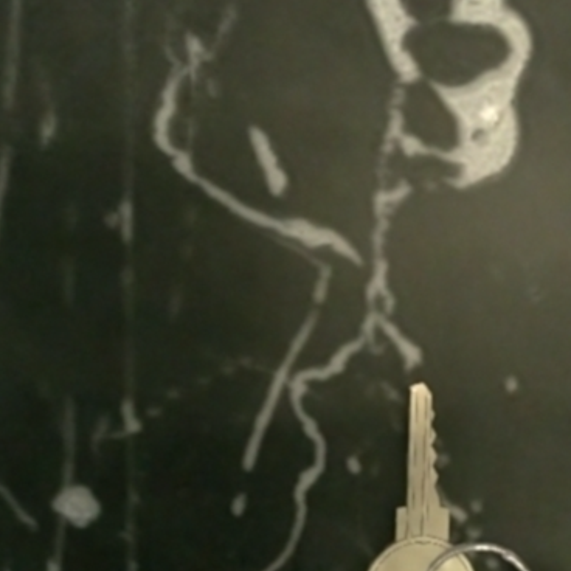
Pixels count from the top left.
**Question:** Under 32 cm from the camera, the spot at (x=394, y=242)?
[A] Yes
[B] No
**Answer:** [A]

